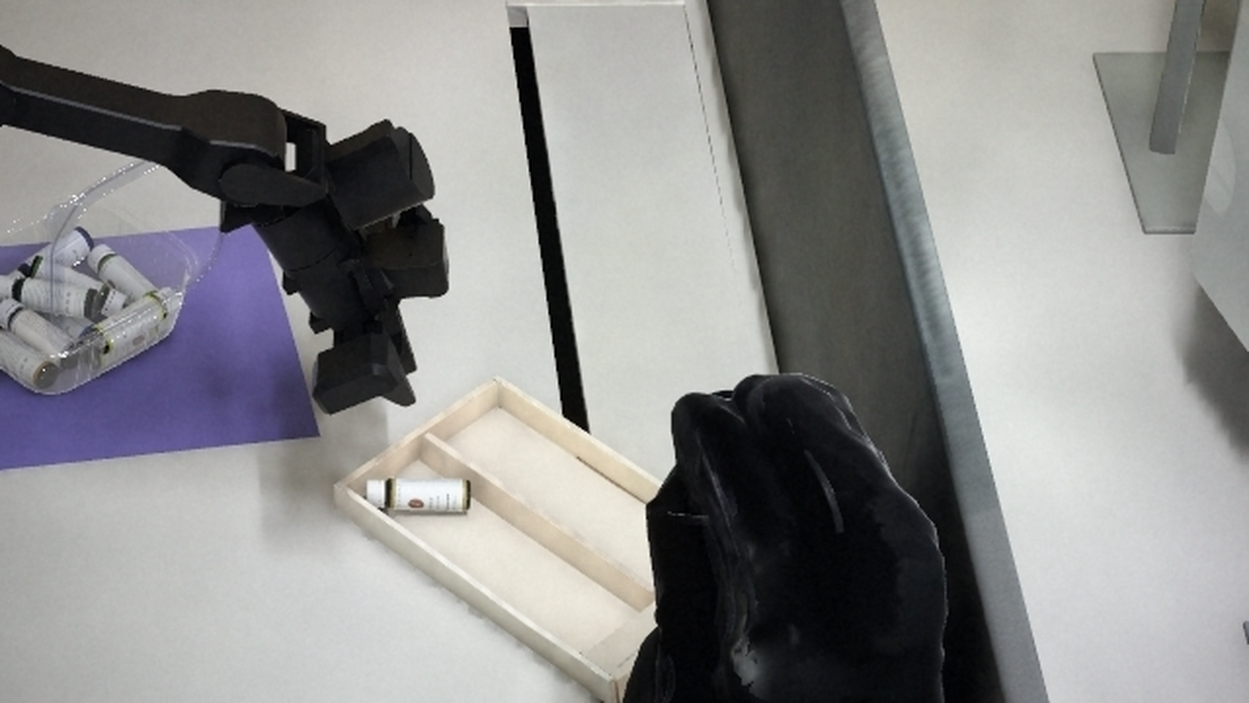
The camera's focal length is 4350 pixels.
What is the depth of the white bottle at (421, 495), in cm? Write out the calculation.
True span ≈ 6.4 cm
Edges: (384, 495), (470, 495)
Apparent span = 470 - 384 = 86 px
Distance from the camera = focal length * true span / apparent span = 4350 * 6.4 / 86 = 323.7 cm
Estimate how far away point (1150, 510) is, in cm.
334.3
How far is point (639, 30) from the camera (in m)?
3.755
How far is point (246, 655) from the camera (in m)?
3.160
